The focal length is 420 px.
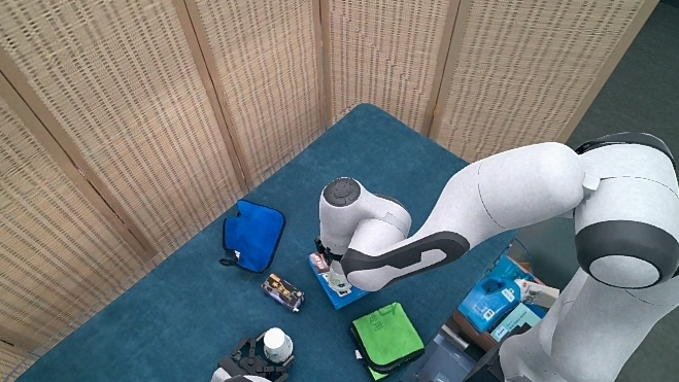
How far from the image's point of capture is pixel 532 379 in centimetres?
94.7

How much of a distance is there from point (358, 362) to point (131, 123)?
0.951 m

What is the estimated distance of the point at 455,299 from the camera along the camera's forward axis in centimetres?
114.8

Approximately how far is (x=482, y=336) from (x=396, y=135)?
0.882m

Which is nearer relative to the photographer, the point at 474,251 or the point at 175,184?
the point at 474,251

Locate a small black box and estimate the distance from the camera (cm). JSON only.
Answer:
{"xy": [289, 298], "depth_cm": 111.3}

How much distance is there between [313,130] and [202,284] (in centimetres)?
105.1

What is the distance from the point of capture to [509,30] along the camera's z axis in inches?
57.34

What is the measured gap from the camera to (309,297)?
1150 millimetres

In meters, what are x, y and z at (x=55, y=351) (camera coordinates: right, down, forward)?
(-0.729, 0.412, 1.062)

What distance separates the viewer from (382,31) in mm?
1586

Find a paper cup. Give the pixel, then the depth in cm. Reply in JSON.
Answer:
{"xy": [282, 348], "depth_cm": 100.0}

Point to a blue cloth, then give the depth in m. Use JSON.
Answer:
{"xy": [255, 228], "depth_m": 1.242}

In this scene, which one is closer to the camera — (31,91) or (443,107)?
(31,91)

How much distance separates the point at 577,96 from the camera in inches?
63.68

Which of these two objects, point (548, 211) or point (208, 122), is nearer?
point (548, 211)

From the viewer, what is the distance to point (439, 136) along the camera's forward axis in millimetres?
1959

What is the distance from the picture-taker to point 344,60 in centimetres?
174.2

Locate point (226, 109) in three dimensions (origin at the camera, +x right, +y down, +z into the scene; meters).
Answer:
(-0.411, -0.295, 1.526)

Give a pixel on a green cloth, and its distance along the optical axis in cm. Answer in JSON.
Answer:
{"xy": [376, 334], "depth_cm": 106.6}

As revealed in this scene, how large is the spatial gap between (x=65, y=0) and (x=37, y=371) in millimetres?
899
